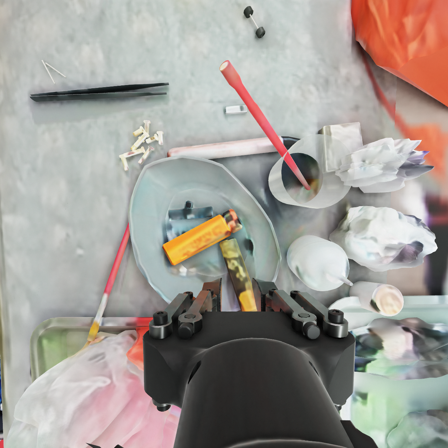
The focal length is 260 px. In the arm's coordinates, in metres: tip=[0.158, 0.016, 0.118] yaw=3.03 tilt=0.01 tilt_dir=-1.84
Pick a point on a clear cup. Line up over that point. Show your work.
Clear cup: at (296, 174)
Where the gripper would land: (235, 273)
Error right in the picture ≈ 0.056 m
Error up in the picture ≈ 0.094 m
Picture right, in the arm's axes = (cos(yaw), sin(yaw)) = (cos(3.03), sin(3.03)) = (-0.994, 0.111)
Picture up, in the arm's axes = (-sin(yaw), cos(yaw)) = (-0.111, -0.994)
Move = error right * picture right + error up * picture up = 0.056 * (-0.994, 0.111) + 0.094 * (-0.111, -0.994) = (-0.066, -0.087) m
New position = tip + move = (0.158, 0.016) + (-0.066, -0.087) = (0.092, -0.071) m
Length of the move = sqrt((-0.066)^2 + (-0.087)^2) = 0.109 m
Already lined up (within 0.02 m)? 0.109 >= 0.02, so no
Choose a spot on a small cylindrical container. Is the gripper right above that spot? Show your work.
Small cylindrical container: at (369, 295)
Where the gripper would land: (235, 273)
Error right in the picture ≈ 0.123 m
Error up in the picture ≈ -0.018 m
Picture right, in the arm's axes = (cos(yaw), sin(yaw)) = (cos(3.03), sin(3.03)) = (-0.994, 0.111)
Picture up, in the arm's axes = (-sin(yaw), cos(yaw)) = (-0.111, -0.994)
Move = error right * picture right + error up * picture up = 0.123 * (-0.994, 0.111) + (-0.018) * (-0.111, -0.994) = (-0.120, 0.032) m
New position = tip + move = (0.158, 0.016) + (-0.120, 0.032) = (0.038, 0.048) m
Length of the move = sqrt((-0.120)^2 + 0.032^2) = 0.124 m
Lined up (within 0.02 m)? 0.124 >= 0.02, so no
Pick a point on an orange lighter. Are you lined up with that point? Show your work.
Orange lighter: at (198, 240)
Where the gripper would land: (235, 273)
Error right in the picture ≈ -0.036 m
Error up in the picture ≈ 0.032 m
Picture right, in the arm's axes = (cos(yaw), sin(yaw)) = (cos(3.03), sin(3.03)) = (-0.994, 0.111)
Picture up, in the arm's axes = (-sin(yaw), cos(yaw)) = (-0.111, -0.994)
Move = error right * picture right + error up * picture up = -0.036 * (-0.994, 0.111) + 0.032 * (-0.111, -0.994) = (0.032, -0.036) m
New position = tip + move = (0.158, 0.016) + (0.032, -0.036) = (0.190, -0.020) m
Length of the move = sqrt(0.032^2 + (-0.036)^2) = 0.048 m
Lined up (within 0.02 m)? 0.048 >= 0.02, so no
